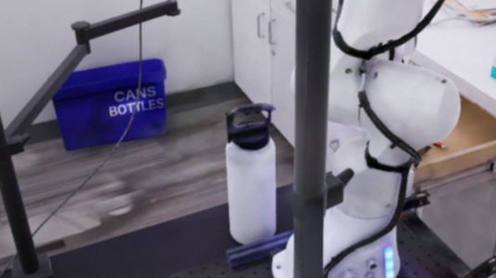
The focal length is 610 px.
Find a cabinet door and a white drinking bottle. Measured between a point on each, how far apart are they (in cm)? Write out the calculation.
Cabinet door: pixel (252, 69), depth ~ 283.1 cm
White drinking bottle: pixel (260, 220), depth ~ 113.3 cm
Offset across the image ~ 36.7 cm
Depth offset = 283.1 - 113.3 = 169.8 cm
Total distance = sqrt(offset across the image**2 + depth offset**2) = sqrt(36.7**2 + 169.8**2) = 173.7 cm
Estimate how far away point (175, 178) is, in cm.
258.2
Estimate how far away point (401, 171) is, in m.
0.92
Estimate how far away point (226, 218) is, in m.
1.23
